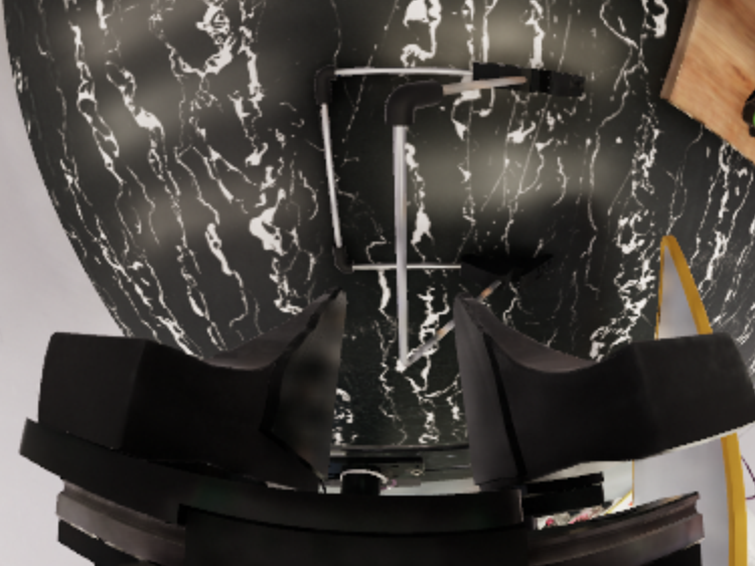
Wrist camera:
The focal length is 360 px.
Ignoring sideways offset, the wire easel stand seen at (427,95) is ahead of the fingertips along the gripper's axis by four centimetres.
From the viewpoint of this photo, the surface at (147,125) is twenty centimetres away.
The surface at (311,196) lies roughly fifteen centimetres from the fingertips.
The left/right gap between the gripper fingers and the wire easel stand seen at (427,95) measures one centimetre to the right.
